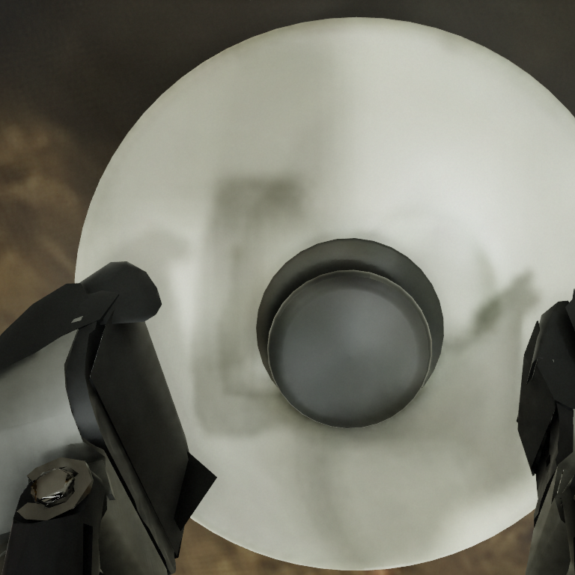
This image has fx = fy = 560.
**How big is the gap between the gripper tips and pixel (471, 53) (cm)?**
6.9

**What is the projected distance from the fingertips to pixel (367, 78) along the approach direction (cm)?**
4.0

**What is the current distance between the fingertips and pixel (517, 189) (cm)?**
5.3

